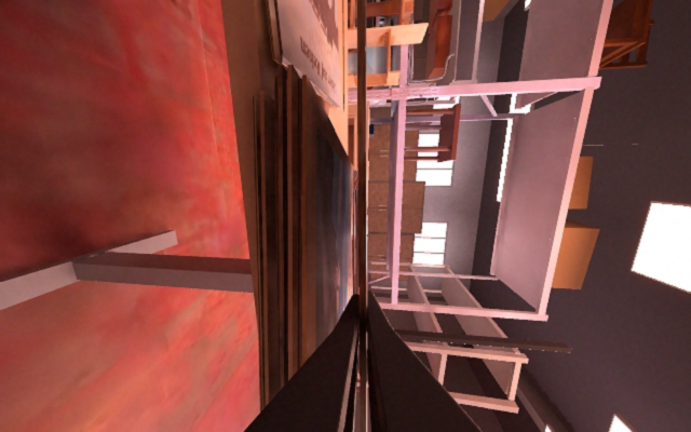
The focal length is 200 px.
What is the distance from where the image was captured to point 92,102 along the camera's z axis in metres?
0.611

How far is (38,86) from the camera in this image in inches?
20.15

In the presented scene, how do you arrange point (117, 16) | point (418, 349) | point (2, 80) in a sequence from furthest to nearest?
point (418, 349)
point (117, 16)
point (2, 80)

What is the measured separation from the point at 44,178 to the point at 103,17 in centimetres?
52.9

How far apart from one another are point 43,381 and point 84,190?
512 millimetres

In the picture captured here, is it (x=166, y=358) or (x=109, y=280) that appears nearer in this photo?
(x=109, y=280)

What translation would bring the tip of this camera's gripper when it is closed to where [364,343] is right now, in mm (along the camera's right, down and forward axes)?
(-1, 8, -23)

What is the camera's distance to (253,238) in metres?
0.183

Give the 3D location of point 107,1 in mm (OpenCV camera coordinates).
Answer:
(-748, -674, 640)

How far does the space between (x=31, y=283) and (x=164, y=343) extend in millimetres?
516

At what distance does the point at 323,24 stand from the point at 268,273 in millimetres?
347

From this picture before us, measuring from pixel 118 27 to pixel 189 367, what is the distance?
1369 mm

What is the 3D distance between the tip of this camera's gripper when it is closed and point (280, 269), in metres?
0.055

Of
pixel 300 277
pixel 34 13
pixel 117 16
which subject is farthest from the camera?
pixel 117 16

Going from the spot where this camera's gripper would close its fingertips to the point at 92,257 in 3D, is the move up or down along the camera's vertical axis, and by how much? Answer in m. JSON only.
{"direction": "down", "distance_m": 0.074}

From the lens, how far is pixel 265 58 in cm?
15.9

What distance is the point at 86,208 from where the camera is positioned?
0.604 metres

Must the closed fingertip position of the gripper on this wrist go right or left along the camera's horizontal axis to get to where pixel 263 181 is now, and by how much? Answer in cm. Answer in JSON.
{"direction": "left", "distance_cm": 6.4}

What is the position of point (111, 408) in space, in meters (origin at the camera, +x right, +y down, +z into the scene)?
(-0.773, 0.638, 0.673)

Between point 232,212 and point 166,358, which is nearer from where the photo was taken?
point 166,358

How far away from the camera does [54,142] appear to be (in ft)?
1.771

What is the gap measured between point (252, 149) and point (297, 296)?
4.73 inches

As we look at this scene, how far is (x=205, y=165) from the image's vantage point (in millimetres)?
1031

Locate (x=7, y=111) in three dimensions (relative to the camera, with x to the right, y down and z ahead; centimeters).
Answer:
(-77.9, -24.0, 46.9)

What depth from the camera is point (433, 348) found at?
1.570 m

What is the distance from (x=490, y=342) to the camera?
1.491 meters

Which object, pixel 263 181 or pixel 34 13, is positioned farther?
pixel 34 13
